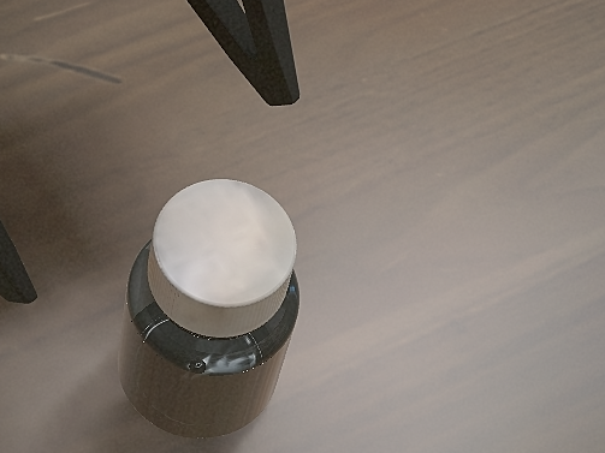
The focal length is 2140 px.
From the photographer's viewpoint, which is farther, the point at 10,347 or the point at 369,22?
the point at 369,22

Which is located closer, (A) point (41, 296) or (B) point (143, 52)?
(A) point (41, 296)

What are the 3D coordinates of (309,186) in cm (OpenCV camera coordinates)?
(0.2, -1.2, 65.1)

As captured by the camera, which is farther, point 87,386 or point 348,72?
point 348,72

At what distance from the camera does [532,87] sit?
2.228ft

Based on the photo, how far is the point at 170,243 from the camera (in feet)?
1.787

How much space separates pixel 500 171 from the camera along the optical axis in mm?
663

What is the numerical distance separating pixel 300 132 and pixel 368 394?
0.292ft

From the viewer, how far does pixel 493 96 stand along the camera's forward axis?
675mm

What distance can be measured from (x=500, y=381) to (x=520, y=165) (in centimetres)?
7.4

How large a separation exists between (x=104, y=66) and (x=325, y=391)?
125 mm

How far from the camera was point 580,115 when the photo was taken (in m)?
0.676

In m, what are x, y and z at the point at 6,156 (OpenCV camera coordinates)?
(-0.089, -0.021, 0.642)

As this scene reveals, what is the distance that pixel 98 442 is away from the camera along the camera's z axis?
0.604 metres

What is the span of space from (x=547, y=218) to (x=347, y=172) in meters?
0.063

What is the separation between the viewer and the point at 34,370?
0.611 m

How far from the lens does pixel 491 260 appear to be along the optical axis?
64.8 centimetres
